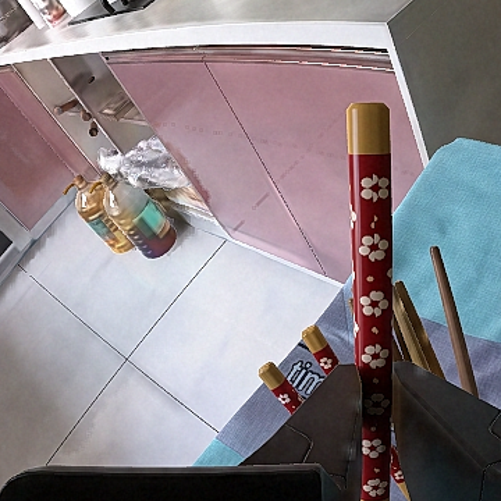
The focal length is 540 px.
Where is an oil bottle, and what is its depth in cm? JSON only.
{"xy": [156, 233], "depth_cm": 175.0}
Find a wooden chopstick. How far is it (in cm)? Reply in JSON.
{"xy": [379, 210], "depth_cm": 9.4}
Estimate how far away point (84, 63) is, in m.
1.388
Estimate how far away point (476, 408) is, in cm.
8.0
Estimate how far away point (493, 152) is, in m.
0.518
